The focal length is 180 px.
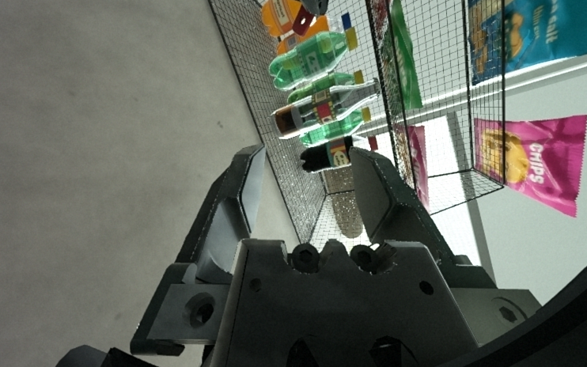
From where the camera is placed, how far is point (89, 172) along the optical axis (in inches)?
4.19

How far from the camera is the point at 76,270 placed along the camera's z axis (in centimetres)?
9.4

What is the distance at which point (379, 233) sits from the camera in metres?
0.074

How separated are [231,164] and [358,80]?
1.268ft

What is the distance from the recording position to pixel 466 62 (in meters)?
0.359

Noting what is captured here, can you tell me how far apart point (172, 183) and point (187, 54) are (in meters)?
0.142

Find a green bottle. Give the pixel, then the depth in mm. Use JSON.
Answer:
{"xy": [315, 50], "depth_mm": 313}

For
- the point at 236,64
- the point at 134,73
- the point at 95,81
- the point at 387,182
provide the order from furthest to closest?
the point at 236,64, the point at 134,73, the point at 95,81, the point at 387,182

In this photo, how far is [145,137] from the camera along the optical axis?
138 millimetres

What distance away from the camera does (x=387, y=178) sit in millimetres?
69

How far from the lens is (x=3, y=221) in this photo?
79 mm

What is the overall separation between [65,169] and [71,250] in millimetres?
43

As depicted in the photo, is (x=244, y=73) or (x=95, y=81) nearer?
(x=95, y=81)

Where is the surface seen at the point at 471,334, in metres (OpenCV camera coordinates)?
(0.024, 0.020, 0.023)

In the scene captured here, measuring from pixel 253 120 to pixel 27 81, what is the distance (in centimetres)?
20.3

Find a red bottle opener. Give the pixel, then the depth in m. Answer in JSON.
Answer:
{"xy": [301, 14], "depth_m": 0.211}

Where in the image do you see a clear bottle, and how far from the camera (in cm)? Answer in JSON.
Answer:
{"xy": [323, 109], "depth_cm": 28.3}

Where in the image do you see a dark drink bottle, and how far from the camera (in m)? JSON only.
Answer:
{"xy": [336, 158], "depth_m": 0.375}

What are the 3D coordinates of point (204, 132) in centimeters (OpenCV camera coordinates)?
(-9.3, -5.3, 19.0)

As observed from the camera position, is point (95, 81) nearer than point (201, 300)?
No

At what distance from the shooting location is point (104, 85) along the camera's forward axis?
122 millimetres

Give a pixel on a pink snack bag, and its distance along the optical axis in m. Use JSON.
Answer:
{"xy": [545, 153], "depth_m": 0.243}

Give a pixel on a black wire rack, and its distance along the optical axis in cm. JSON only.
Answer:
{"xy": [475, 170], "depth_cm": 40.7}
